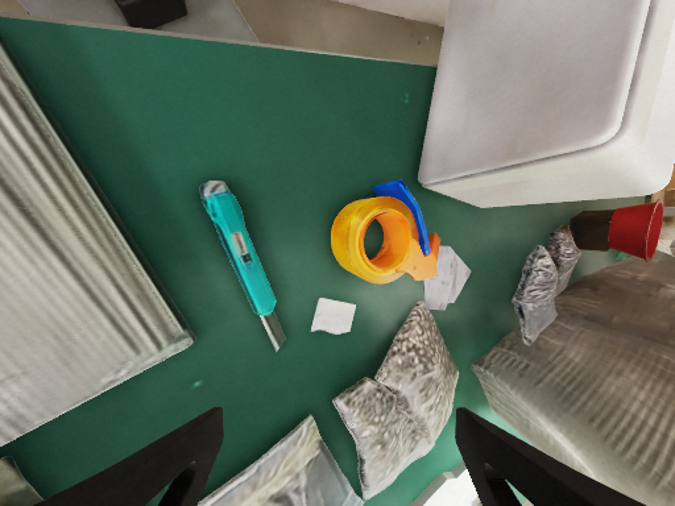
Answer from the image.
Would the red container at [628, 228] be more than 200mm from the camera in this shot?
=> Yes.
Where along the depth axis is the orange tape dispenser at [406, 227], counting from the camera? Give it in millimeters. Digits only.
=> 250
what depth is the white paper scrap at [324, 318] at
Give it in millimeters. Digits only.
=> 271
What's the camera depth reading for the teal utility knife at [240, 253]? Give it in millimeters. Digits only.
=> 206
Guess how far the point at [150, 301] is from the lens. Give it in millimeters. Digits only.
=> 170
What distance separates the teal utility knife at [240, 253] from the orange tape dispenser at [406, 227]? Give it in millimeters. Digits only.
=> 193
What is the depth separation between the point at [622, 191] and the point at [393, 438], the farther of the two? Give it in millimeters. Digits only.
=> 85
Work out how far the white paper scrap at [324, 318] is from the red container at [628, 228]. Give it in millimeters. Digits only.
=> 771
